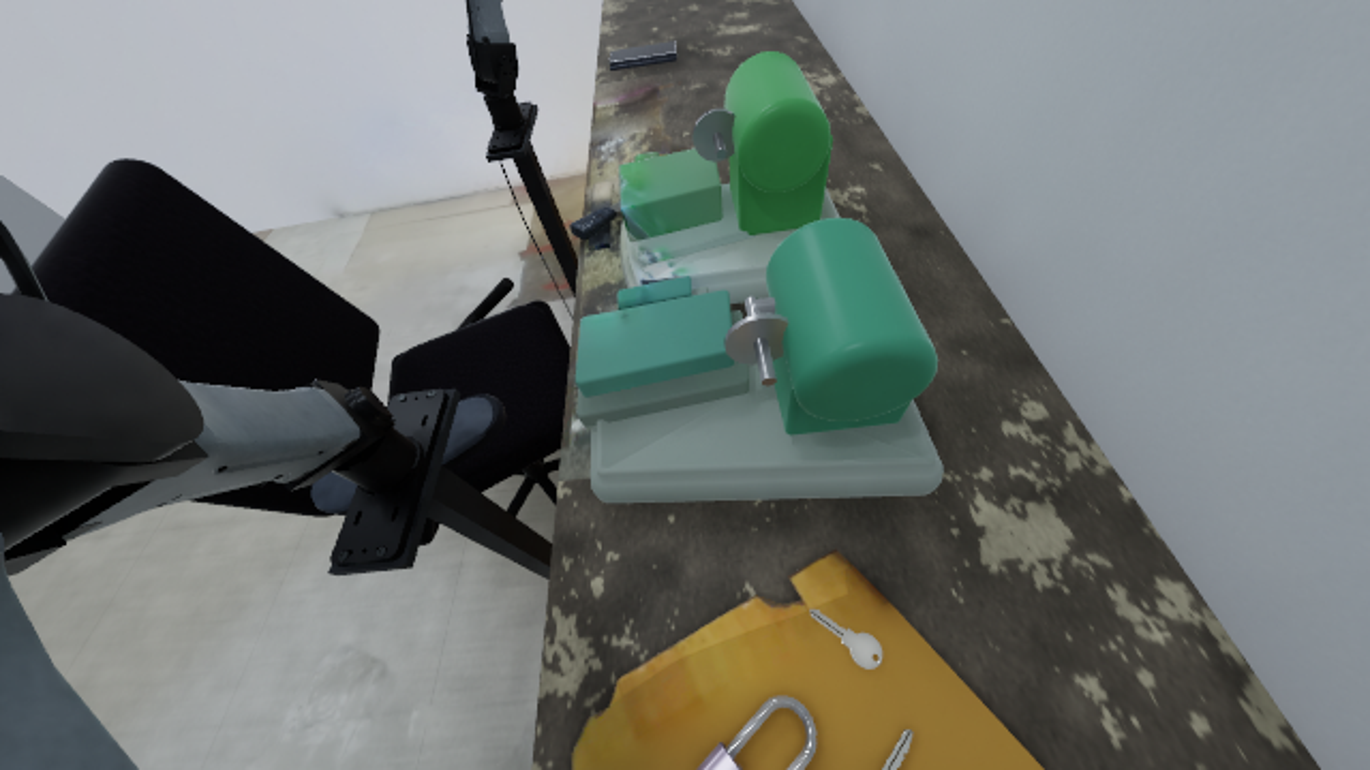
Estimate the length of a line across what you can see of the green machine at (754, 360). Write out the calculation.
Physical size: about 31.7 cm
Edges: (576, 365), (937, 355)
Size in pixels = sqrt((937 - 576)^2 + (365 - 355)^2) = 361 px
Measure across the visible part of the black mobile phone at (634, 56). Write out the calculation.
Physical size: about 16.4 cm
Edges: (610, 61), (675, 50)
Size in pixels = sqrt((675 - 610)^2 + (61 - 50)^2) = 66 px
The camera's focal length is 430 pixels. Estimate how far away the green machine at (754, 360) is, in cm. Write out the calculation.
Depth = focal length * physical size / size in pixels = 430 * 31.7 / 361 = 37.8 cm
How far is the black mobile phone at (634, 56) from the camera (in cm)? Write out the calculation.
Depth = focal length * physical size / size in pixels = 430 * 16.4 / 66 = 106.8 cm
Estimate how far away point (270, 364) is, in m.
0.784
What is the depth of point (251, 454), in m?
0.233
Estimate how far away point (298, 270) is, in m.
0.979
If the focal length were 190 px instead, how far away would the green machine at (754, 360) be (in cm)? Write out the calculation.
Depth = focal length * physical size / size in pixels = 190 * 31.7 / 361 = 16.7 cm
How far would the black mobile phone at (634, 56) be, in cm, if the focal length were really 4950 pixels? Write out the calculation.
Depth = focal length * physical size / size in pixels = 4950 * 16.4 / 66 = 1230.0 cm
